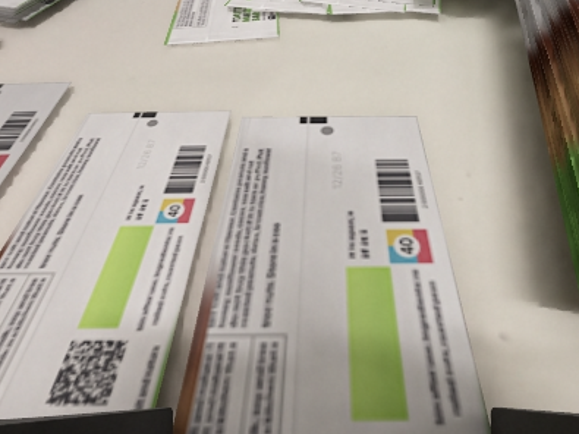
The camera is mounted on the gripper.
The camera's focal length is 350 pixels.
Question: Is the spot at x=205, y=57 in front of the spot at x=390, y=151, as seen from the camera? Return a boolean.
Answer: false

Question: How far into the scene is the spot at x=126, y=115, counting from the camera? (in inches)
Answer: 8.0 inches

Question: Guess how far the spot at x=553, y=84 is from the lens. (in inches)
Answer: 5.2 inches

